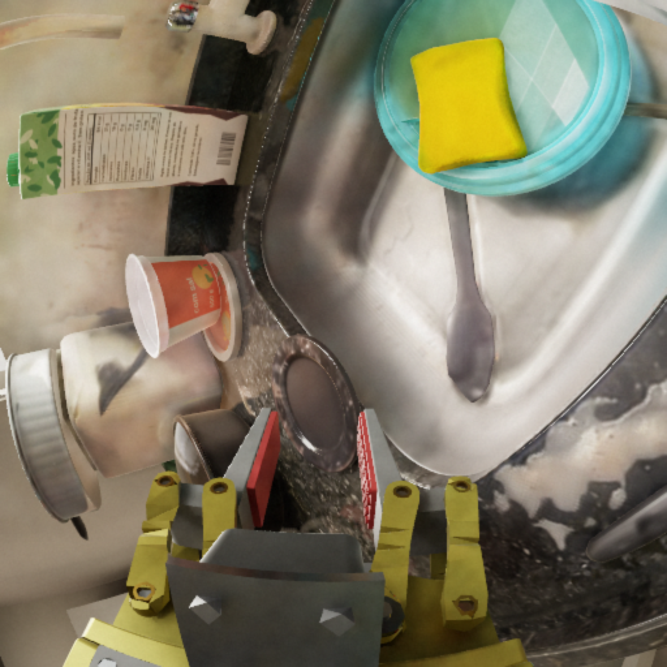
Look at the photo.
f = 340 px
Query: How much distance separates the camera from the yellow sponge at (x=482, y=110), in cm? Round it. Don't use digits.
Result: Seventeen centimetres.
Query: So how far away from us is the juice carton at (x=194, y=151) in this picture, in cm? Round it. Don't use digits.
Result: Twenty-six centimetres.
Query: Need depth of the grey serving spoon at (x=463, y=344) from the camera. Measure in cm. Round it. Don't use digits.
Result: Twenty-eight centimetres.
Query: please estimate depth for the plastic container at (x=177, y=301)
Measure in cm. Round it. Don't use digits.
Result: Thirty-two centimetres.
Query: what is distance of the point at (x=665, y=399) to the camera
Measure in cm. Round it. Don't use digits.
Result: Eight centimetres.
Query: From where the camera sits, does the point at (x=228, y=72) lie nearer than the point at (x=581, y=454)?
Result: Nope.
